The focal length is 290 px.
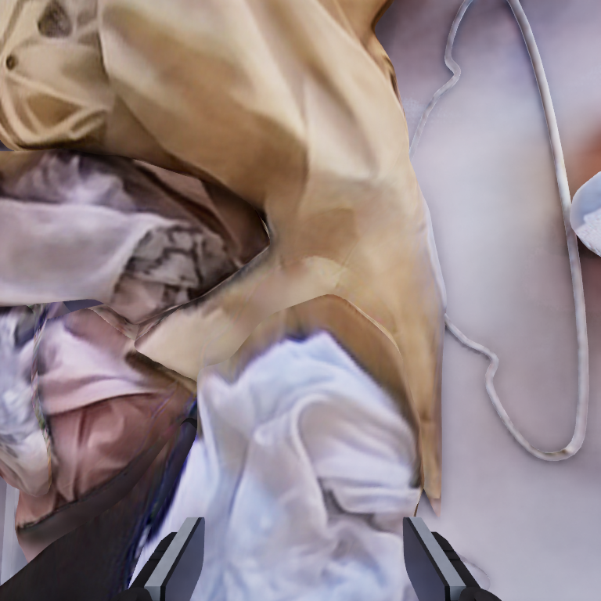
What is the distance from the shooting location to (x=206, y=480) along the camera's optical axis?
149mm

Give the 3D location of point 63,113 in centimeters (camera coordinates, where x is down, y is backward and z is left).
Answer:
(-11.2, -17.5, 14.2)

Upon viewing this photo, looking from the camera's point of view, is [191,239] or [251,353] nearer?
[251,353]

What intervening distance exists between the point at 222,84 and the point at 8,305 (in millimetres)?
164

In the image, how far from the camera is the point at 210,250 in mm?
177

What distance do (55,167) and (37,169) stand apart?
0.42 inches

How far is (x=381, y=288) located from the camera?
18.7 cm

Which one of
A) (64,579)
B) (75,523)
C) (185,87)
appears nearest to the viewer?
(185,87)

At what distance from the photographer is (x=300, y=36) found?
14.4 centimetres

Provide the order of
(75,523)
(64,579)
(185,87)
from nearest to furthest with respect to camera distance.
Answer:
(185,87) < (64,579) < (75,523)

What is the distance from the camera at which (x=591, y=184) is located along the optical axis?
147mm

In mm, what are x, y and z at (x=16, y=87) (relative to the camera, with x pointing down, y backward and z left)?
(-140, -192, 187)

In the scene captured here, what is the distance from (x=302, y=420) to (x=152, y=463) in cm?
11.3

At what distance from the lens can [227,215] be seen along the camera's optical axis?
0.579ft

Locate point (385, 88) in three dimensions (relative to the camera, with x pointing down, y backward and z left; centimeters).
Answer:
(-10.8, -15.0, -4.4)

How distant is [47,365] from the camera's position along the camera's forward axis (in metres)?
0.169

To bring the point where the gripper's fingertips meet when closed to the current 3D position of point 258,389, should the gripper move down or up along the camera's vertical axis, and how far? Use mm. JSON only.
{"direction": "up", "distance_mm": 60}

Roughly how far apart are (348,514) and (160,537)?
99mm

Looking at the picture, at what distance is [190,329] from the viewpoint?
18.1cm

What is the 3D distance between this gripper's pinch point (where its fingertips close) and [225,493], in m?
0.042

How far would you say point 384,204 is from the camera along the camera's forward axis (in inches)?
6.17

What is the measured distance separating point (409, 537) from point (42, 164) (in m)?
0.271

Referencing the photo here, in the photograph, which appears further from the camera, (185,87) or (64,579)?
(64,579)

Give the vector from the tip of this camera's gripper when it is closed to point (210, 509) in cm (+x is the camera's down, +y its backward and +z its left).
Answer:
(0.2, -1.6, 4.7)

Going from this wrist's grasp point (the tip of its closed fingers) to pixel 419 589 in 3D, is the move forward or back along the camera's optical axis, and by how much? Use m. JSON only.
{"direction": "back", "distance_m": 0.022}

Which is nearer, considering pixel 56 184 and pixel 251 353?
pixel 251 353

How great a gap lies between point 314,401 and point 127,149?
6.71 inches
